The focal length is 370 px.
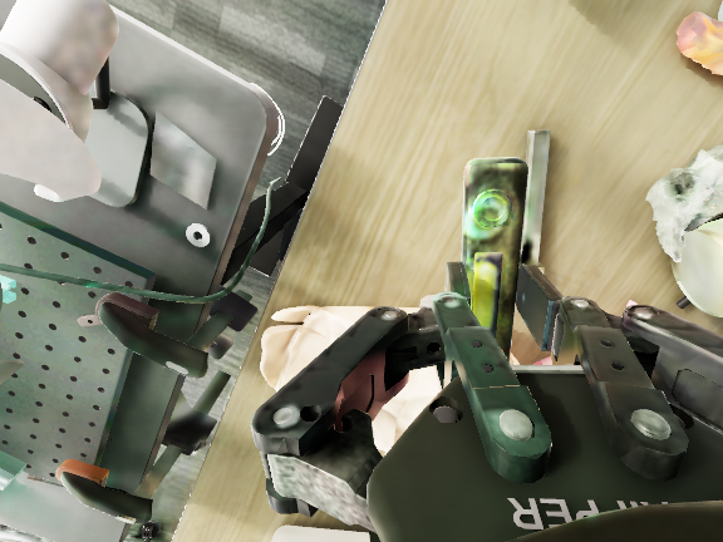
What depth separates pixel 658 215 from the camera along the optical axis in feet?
0.884

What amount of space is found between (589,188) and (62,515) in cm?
67.9

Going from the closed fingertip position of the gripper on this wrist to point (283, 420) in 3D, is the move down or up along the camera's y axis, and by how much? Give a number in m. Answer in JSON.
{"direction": "down", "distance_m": 0.027}

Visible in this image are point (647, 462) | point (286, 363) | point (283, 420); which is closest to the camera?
point (647, 462)

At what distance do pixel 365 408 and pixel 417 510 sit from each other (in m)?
0.045

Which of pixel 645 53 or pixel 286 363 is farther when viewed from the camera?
pixel 286 363

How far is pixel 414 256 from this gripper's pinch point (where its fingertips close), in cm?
15.0

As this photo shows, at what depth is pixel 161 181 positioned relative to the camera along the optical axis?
0.287 meters

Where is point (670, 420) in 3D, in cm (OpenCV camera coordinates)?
(6.0, 2.9, 6.4)

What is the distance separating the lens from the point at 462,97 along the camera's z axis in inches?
10.19

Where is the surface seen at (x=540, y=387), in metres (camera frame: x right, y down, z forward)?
(0.045, 0.029, 0.087)

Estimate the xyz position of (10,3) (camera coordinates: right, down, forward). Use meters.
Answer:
(-0.216, -0.167, 0.255)

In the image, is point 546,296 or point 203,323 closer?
point 546,296

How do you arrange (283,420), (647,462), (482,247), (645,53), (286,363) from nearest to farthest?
(647,462), (283,420), (482,247), (645,53), (286,363)

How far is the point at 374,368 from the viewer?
0.106 m

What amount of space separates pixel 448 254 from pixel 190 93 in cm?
22.1

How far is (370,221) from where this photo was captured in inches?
12.03

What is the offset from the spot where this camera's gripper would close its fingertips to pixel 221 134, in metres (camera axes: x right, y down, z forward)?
(-0.155, -0.101, 0.104)

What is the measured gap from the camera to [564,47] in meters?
0.237

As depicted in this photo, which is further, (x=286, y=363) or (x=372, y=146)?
(x=286, y=363)

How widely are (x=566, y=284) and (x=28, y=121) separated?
354mm

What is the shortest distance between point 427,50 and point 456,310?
0.214 metres

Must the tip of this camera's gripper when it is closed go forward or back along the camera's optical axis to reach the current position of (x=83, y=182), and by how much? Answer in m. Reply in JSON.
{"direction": "forward", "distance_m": 0.040}

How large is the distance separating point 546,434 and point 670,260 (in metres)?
0.318

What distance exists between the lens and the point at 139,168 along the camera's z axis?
0.283m

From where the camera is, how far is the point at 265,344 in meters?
0.332

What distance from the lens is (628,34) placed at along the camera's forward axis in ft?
0.750
